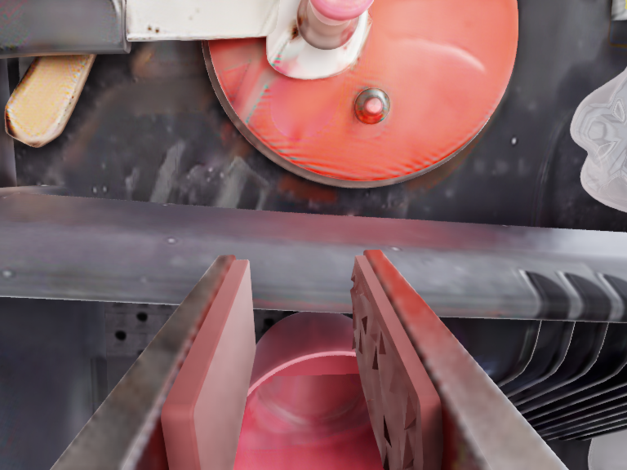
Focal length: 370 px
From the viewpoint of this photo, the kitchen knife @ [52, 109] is 19 centimeters away.
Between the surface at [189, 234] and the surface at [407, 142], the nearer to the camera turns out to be the surface at [189, 234].
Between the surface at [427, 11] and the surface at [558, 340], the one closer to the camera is the surface at [558, 340].
